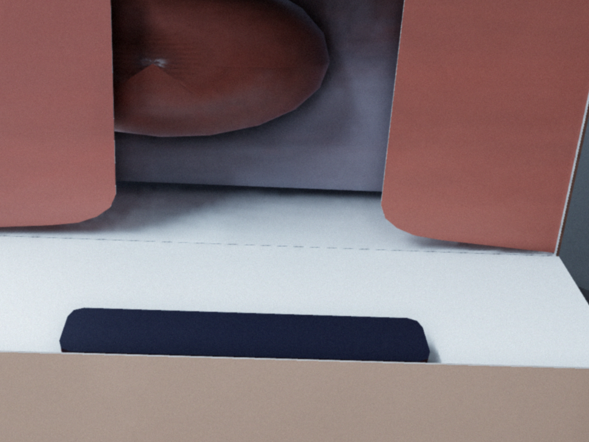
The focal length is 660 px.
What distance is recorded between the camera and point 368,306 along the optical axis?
109 millimetres

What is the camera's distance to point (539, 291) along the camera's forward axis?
116 mm

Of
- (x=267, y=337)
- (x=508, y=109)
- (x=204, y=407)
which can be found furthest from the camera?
(x=508, y=109)

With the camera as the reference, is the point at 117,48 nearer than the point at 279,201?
Yes

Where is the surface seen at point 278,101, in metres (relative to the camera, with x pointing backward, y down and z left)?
(-0.125, -0.023, 0.003)

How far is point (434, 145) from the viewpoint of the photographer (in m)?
0.117

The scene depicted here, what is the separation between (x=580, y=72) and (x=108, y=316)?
0.088 metres

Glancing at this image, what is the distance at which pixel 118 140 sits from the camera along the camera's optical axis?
14.3cm

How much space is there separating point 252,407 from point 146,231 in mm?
56

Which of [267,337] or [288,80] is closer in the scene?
[267,337]

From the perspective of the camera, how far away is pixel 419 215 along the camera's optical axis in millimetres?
121

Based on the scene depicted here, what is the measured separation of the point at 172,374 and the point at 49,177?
56mm

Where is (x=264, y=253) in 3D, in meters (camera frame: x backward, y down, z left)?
(-0.118, 0.006, 0.005)

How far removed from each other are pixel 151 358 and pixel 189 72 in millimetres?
60

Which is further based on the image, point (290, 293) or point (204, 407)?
point (290, 293)

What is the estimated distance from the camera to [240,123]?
126 mm

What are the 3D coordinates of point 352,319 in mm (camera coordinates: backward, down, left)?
(-100, 15, -9)

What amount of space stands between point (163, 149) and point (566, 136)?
81 mm

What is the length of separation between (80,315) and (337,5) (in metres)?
0.082

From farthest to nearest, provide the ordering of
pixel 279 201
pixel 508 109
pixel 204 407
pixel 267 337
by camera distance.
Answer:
pixel 279 201 → pixel 508 109 → pixel 267 337 → pixel 204 407

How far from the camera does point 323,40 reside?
0.432 ft

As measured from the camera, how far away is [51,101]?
0.360ft

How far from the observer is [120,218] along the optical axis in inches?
5.07
